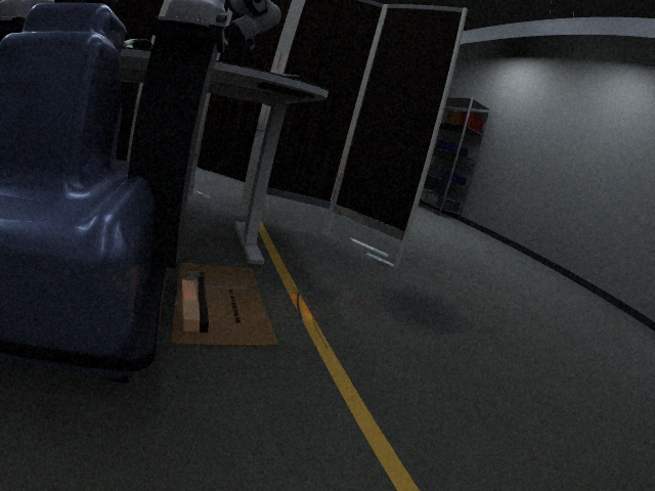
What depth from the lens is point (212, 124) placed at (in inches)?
72.57

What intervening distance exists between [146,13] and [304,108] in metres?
1.130

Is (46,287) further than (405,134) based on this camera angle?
No

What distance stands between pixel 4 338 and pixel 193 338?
18.89 inches

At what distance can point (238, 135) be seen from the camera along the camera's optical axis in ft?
5.857

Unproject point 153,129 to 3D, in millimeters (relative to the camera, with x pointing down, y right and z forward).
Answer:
(-257, -386, 597)

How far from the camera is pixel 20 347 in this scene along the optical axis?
32.7cm

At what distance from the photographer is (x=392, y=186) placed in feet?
5.456

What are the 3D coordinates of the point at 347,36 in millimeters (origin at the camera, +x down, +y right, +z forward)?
(-1225, 117, 1579)

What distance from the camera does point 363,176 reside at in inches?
69.15

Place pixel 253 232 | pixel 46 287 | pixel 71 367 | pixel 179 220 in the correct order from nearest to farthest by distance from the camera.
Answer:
pixel 46 287 < pixel 71 367 < pixel 179 220 < pixel 253 232

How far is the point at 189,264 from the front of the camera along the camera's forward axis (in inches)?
43.76

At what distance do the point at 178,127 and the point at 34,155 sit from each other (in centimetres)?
32.3

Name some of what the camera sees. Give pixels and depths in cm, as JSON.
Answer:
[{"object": "flat carton", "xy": [239, 310], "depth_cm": 93.0}]

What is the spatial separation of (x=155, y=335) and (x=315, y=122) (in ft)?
5.070

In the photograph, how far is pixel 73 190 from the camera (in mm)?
446

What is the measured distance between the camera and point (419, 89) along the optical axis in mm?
1490

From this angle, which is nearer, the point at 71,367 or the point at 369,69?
the point at 71,367
